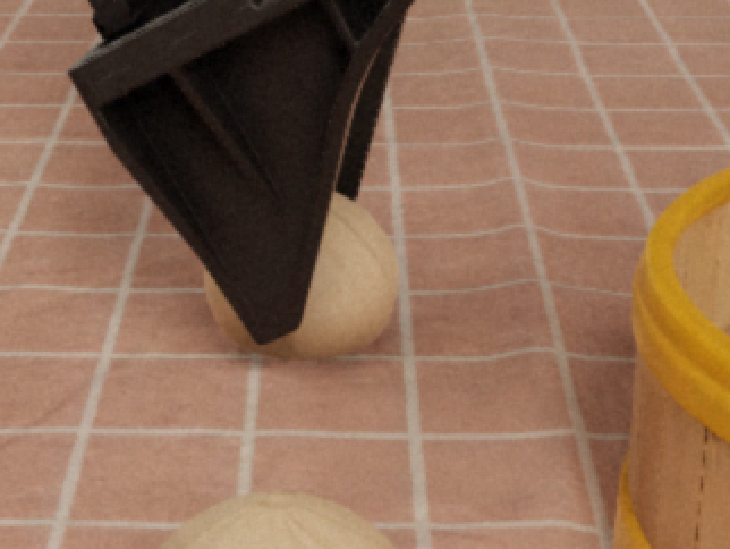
> Is it the case that pixel <590, 241> is closer to the camera than pixel <615, 418>?
No.
> depth of pixel <597, 98>
In mm, please.
Pixel <597, 98> sits about 777mm away.
> Does pixel <610, 327> or pixel <243, 470> sit farther from the camera?
Pixel <610, 327> is more distant.
> What's the camera depth reading for pixel <289, 284>? In mm, please.
503mm from the camera.
> Camera distance of pixel <644, 110>? In mm, please.
Somewhere near 764mm.
> I'd like to know the distance between pixel <615, 418> and pixel <243, 470>. In mm, please.
Somewhere around 93mm.
> What's the as-the-crow-flies distance from pixel <597, 98> to pixel <610, 327>? In mm, please.
roughly 232mm
